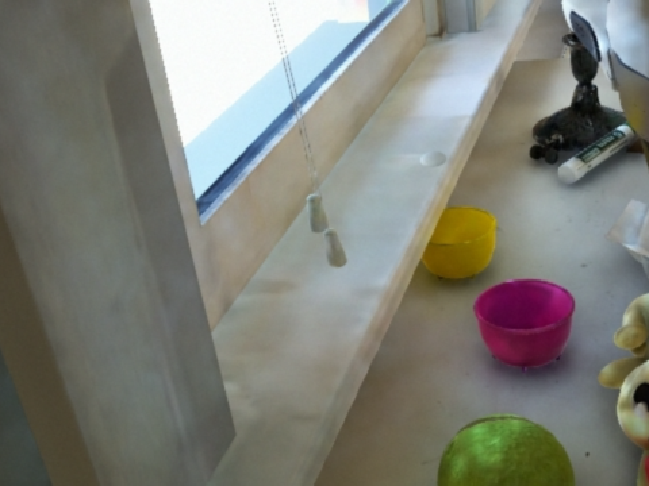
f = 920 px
Question: How far away from the viewer does the magenta plastic cup at pixel (534,339) sit? Report lengths in inches. Digits only.
Answer: 21.2

Question: Determine whether the tiny black buggy at pixel (553,142) is positioned farther from the camera than the spot at pixel (64,253). (Y/N)
Answer: Y

Question: Which is nearer to the camera, would you say: the marker pen at pixel (576,169) or the spot at pixel (150,130)?
Answer: spot at pixel (150,130)

Question: Say the depth of the spot at pixel (426,442). Report lengths in inches. Digits only.
Answer: 20.4

Question: Under 10 inches from the camera, the spot at pixel (142,347)? (Y/N)
Answer: N

Question: Determine whether the spot at pixel (446,104) or the spot at pixel (157,46) is closer to the camera.
Answer: spot at pixel (157,46)

